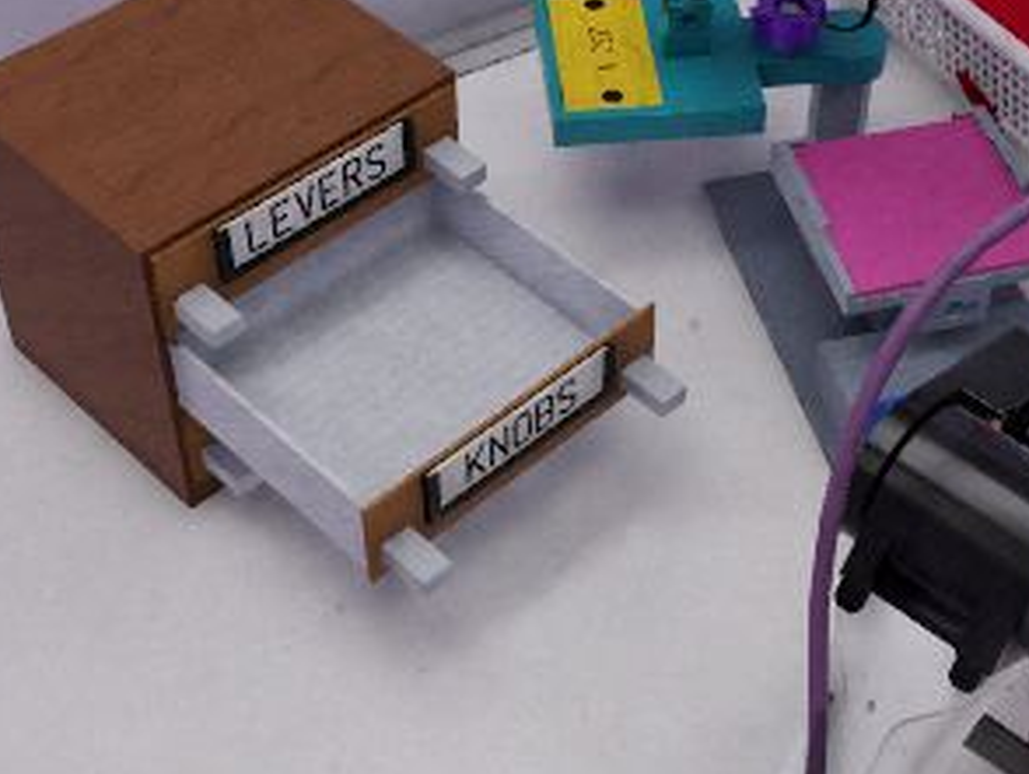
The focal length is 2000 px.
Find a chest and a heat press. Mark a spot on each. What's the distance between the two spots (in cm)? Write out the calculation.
Chest: pixel (117, 274), depth ≈ 105.2 cm
Heat press: pixel (806, 330), depth ≈ 126.8 cm
Gap in the image plane ≈ 37.7 cm
Depth gap = 126.8 - 105.2 = 21.6 cm
Straight-line distance = sqrt(gap in the image plane^2 + depth gap^2) = sqrt(37.7^2 + 21.6^2) = 43.4 cm
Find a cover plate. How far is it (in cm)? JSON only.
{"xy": [610, 22], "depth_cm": 128.1}
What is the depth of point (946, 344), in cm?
121.5
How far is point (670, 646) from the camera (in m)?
1.104
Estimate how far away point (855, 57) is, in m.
1.265
